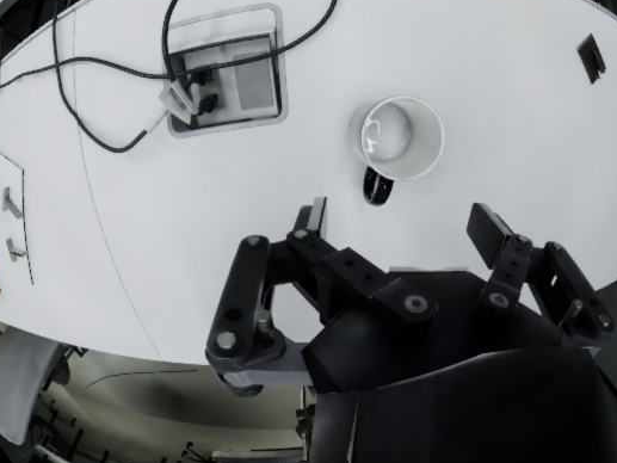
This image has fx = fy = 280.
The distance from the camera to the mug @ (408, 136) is 31.6 centimeters.
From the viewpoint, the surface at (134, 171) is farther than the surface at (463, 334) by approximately 27.8 centimeters.
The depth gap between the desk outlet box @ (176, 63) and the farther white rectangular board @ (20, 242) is 10.1 centimeters.
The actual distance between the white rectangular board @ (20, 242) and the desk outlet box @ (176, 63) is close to 54.4 centimeters.
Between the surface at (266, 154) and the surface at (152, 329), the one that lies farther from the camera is the surface at (152, 329).
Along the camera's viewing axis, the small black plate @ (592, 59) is 23.2 centimeters out.
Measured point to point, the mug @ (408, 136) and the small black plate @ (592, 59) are 41.3 centimeters apart.
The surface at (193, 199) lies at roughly 36.3 centimeters from the camera.
